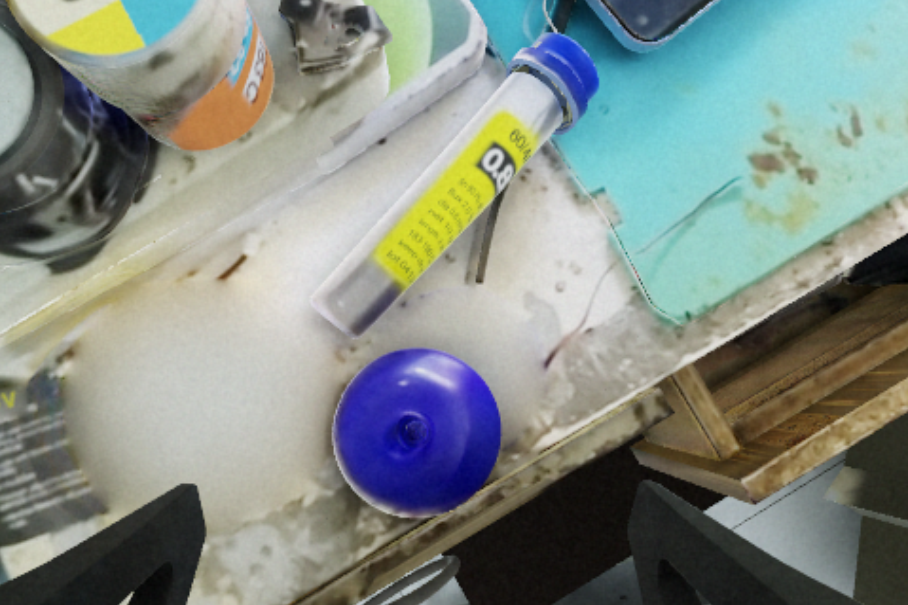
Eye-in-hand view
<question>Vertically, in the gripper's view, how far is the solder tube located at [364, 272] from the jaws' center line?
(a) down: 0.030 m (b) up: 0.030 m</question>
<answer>b</answer>
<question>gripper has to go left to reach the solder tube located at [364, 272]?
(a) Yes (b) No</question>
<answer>a</answer>
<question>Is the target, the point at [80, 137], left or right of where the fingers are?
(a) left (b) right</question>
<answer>a</answer>
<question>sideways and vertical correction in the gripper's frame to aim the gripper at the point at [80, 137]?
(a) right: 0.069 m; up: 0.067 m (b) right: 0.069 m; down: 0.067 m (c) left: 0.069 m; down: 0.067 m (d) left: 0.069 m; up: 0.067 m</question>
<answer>d</answer>
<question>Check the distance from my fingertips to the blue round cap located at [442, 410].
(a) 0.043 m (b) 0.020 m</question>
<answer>a</answer>
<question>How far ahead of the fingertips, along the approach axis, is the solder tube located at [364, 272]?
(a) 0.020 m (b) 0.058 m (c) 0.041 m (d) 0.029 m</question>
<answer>b</answer>
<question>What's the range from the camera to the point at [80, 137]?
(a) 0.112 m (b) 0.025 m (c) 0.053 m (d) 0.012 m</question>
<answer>a</answer>
